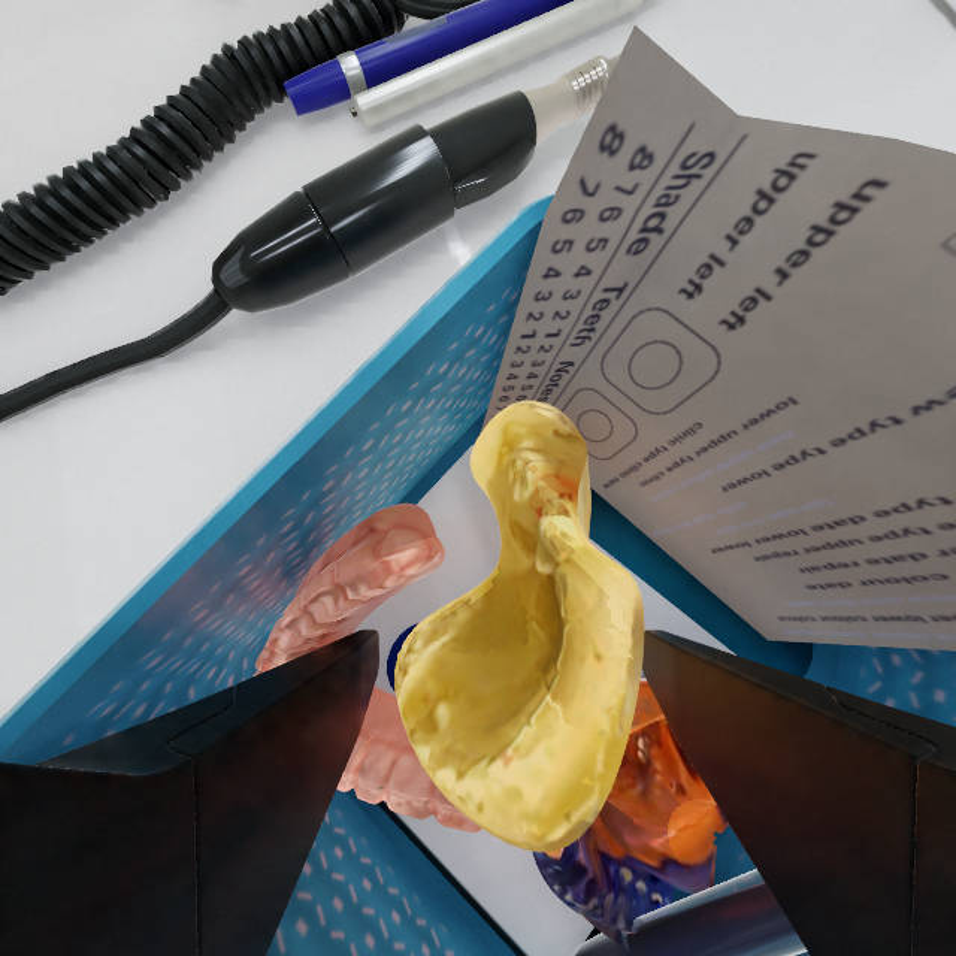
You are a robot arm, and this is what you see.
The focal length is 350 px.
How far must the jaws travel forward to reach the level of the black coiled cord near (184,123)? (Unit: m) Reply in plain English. Counting only the direction the gripper points, the black coiled cord near (184,123) is ahead of the jaw tips by 0.044 m.
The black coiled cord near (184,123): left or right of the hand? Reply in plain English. Relative to the gripper, the black coiled cord near (184,123) is on the left.
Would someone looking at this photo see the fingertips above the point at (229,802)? Yes.
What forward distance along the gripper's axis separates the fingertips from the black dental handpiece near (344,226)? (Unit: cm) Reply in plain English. The gripper's remaining advance to be level with the black dental handpiece near (344,226) is 2.5 cm.
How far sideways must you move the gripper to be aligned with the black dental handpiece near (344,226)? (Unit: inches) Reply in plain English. The left/right gap between the gripper fingers and the black dental handpiece near (344,226) measures 1.9 in left.
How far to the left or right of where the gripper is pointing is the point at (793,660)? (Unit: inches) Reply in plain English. Compared with the fingertips, the point at (793,660) sits off to the side by 3.5 in right.
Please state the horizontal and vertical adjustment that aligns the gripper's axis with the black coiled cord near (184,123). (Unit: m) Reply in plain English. To center the black coiled cord near (184,123) on the tool axis, the gripper moves 0.113 m left and 0.169 m up.
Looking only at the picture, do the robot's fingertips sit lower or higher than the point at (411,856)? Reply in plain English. In the picture, the robot's fingertips appear higher than the point at (411,856).
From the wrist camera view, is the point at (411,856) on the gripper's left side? Yes.
